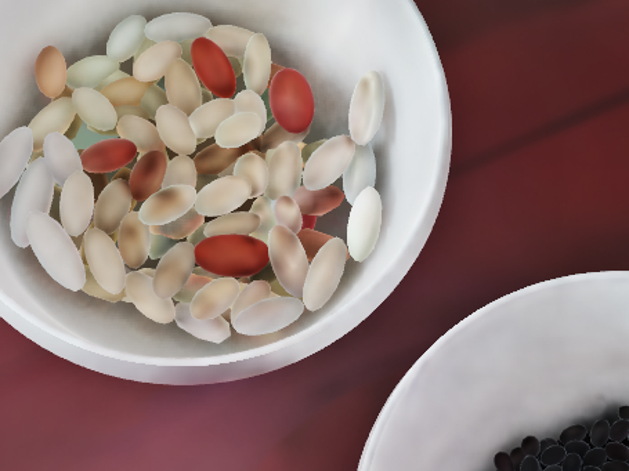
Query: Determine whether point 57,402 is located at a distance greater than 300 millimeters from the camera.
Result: Yes
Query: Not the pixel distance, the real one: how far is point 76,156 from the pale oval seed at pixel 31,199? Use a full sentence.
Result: Taking depth into account, point 76,156 and the pale oval seed at pixel 31,199 are 16 millimeters apart.
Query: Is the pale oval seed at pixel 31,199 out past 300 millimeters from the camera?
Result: Yes
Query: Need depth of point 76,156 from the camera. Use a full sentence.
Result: Point 76,156 has a depth from the camera of 645 millimeters.
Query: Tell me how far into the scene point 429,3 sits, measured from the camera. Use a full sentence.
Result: The estimated depth of point 429,3 from the camera is 689 millimeters.
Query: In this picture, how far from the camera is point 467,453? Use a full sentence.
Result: From the look of it, point 467,453 is 629 millimeters from the camera.
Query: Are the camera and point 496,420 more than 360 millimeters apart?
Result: Yes
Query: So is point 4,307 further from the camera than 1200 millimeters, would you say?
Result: No
